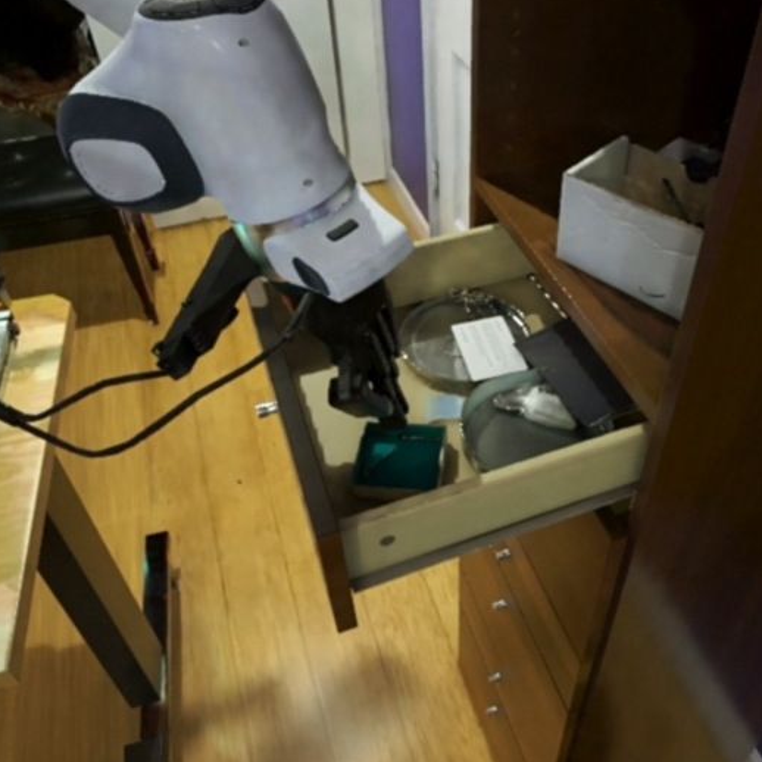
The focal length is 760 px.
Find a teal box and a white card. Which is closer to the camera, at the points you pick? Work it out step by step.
Teal box: pixel (403, 481), depth ≈ 62.4 cm
White card: pixel (492, 359), depth ≈ 71.3 cm
Depths: 62.4 < 71.3
Answer: teal box
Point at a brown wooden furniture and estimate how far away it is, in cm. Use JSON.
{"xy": [534, 606], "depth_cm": 86.8}
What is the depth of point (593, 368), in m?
0.680
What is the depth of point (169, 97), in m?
0.433
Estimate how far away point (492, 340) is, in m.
0.735
